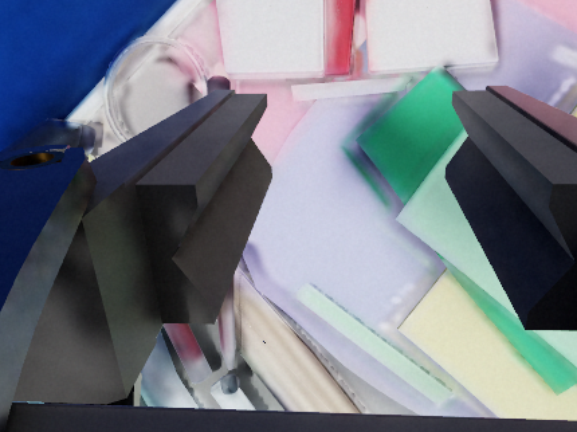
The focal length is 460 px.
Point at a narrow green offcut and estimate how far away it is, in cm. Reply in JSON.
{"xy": [334, 314], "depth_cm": 21.2}
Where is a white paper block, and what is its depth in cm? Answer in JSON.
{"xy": [440, 16], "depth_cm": 21.3}
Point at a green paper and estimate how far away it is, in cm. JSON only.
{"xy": [411, 126], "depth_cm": 20.8}
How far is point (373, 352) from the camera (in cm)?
21.0
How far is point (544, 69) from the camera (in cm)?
21.4
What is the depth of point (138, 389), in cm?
6.0
